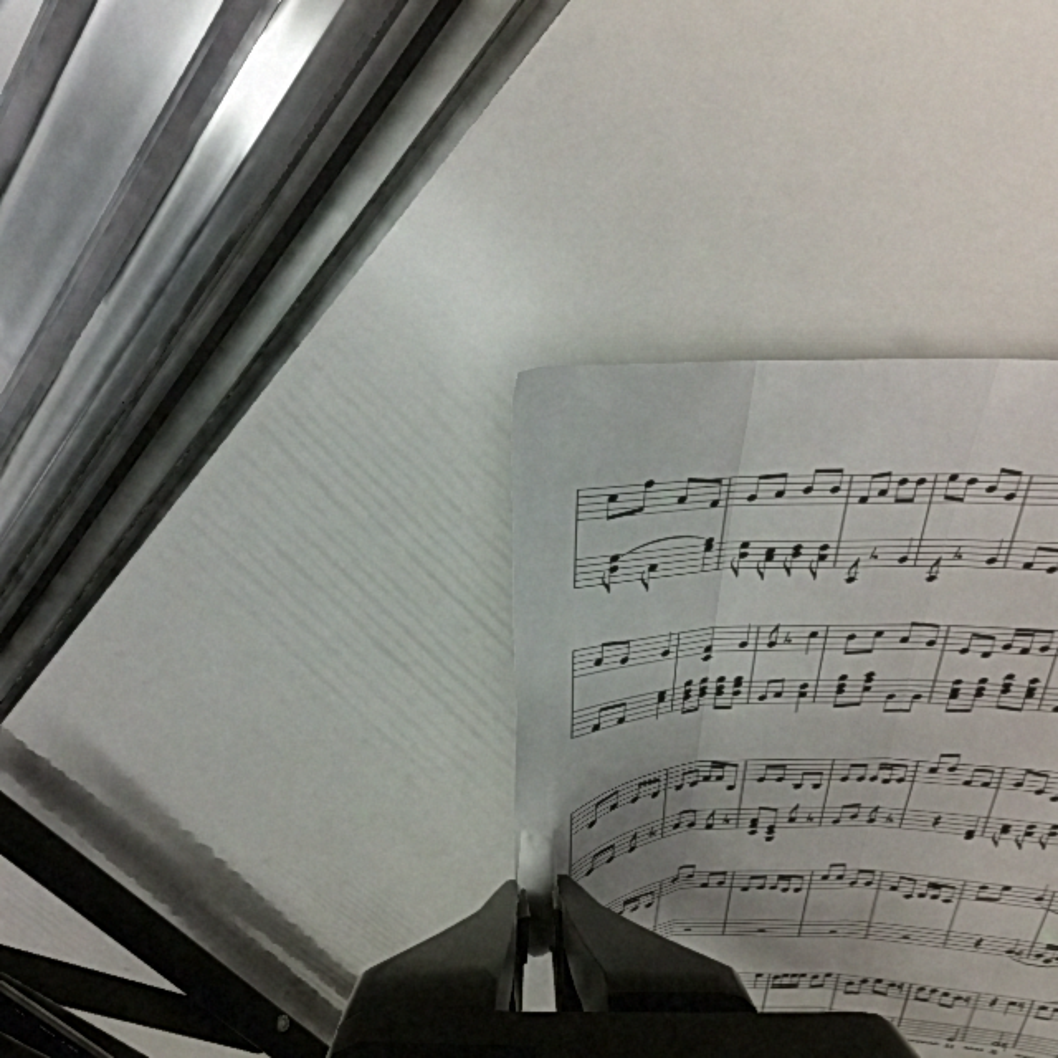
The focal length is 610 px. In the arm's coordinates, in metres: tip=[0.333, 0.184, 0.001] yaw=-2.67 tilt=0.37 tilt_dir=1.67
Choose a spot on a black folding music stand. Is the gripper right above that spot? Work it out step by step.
Black folding music stand: at (38, 1020)
Where the gripper would land: (555, 781)
Gap right in the image: about -0.141 m
Gap up in the image: about -0.052 m
Image right, in the arm's axes = (cos(yaw), sin(yaw)) = (cos(-2.67), sin(-2.67)) = (-0.891, -0.454)
Image up, in the arm's axes = (-sin(yaw), cos(yaw)) = (0.454, -0.891)
Move = gap right * image right + gap up * image up = -0.141 * (-0.891, -0.454) + (-0.052) * (0.454, -0.891) = (0.102, 0.110) m
New position = tip + move = (0.333, 0.184) + (0.102, 0.110) = (0.435, 0.294) m
Distance to move = sqrt(0.102^2 + 0.110^2) = 0.150 m
Lined up (within 0.02 m)? 0.150 >= 0.02, so no
